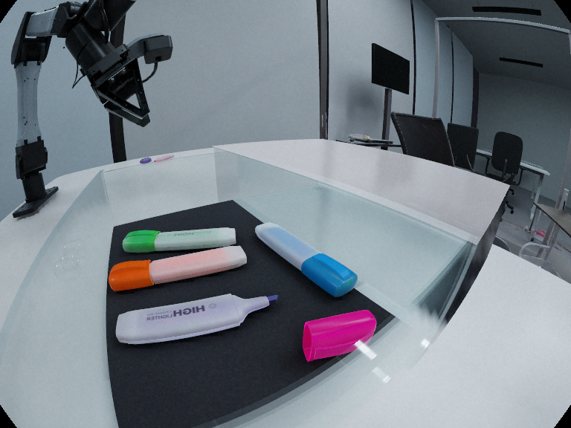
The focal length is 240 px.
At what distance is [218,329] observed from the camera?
0.125m

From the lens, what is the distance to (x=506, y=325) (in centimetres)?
11.7

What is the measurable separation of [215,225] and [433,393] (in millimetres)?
258

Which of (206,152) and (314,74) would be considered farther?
(314,74)

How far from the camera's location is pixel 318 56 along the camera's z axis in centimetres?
155.8

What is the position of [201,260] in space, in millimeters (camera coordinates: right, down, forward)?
(-67, 37, 178)

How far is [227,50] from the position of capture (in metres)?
1.218

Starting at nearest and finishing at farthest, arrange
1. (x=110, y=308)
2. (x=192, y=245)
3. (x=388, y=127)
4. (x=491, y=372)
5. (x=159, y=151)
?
(x=491, y=372), (x=110, y=308), (x=192, y=245), (x=159, y=151), (x=388, y=127)

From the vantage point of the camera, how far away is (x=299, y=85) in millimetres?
1575

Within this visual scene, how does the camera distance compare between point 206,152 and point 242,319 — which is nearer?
point 242,319

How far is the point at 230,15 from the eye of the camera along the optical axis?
1.121 meters

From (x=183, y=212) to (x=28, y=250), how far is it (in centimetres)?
26.2

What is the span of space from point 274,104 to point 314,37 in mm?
676

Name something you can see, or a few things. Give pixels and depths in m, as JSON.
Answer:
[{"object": "orange highlighter", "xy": [181, 270], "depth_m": 0.167}, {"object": "purple highlighter", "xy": [184, 315], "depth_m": 0.123}, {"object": "green cap", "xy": [134, 238], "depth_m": 0.200}, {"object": "blue highlighter", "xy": [279, 236], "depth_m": 0.215}, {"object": "green highlighter", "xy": [189, 238], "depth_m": 0.210}, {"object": "blue cap", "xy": [333, 272], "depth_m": 0.164}]

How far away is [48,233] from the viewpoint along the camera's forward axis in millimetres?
240

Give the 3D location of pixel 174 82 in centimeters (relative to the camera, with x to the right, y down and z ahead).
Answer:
(-65.5, -77.8, 113.8)

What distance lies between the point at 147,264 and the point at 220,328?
8.6 cm

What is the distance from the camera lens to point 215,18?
3.572 feet
